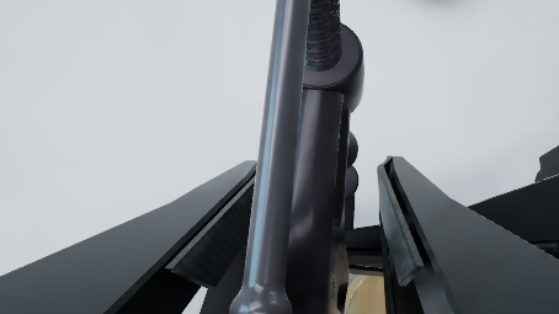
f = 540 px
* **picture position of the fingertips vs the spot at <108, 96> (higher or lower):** lower
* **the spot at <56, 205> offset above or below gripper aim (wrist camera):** 3.4 inches down
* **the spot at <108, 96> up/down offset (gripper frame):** 2.0 inches down
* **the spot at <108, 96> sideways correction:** 4.8 inches left
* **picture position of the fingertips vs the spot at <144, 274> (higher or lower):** higher
